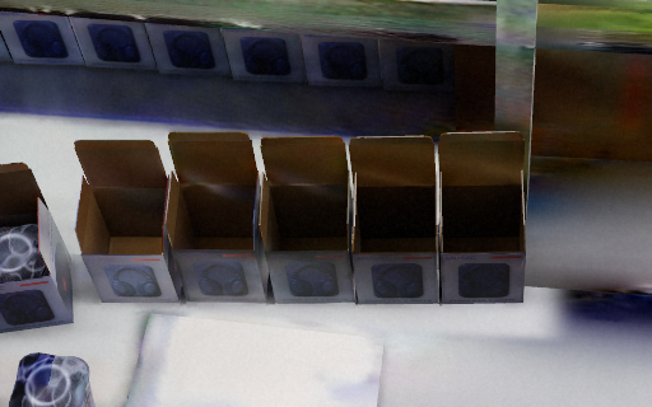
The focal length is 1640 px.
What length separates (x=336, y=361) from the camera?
6.232 ft

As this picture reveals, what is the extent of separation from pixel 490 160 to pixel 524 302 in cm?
19.6

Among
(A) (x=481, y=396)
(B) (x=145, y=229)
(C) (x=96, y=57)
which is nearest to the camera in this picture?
(A) (x=481, y=396)

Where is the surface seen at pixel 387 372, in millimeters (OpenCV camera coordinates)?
(71, 195, 1896)

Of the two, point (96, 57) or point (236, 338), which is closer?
point (236, 338)

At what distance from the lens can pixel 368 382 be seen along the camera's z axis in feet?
6.180

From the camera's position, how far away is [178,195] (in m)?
1.897

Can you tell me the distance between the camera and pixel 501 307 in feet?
6.318

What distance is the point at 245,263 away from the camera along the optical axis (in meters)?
1.875

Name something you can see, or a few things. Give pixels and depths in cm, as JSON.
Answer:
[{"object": "product box", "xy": [389, 215], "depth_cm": 193.6}]

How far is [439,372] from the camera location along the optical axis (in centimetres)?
189.1

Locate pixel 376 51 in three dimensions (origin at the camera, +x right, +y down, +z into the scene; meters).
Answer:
(0.062, -0.188, 2.028)

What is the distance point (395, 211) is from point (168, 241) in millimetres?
268

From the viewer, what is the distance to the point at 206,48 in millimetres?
2075

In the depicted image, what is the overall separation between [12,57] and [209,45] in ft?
0.934

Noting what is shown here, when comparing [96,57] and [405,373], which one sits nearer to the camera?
[405,373]

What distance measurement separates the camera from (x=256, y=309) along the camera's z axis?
6.398 feet

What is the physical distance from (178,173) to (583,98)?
1.567 feet
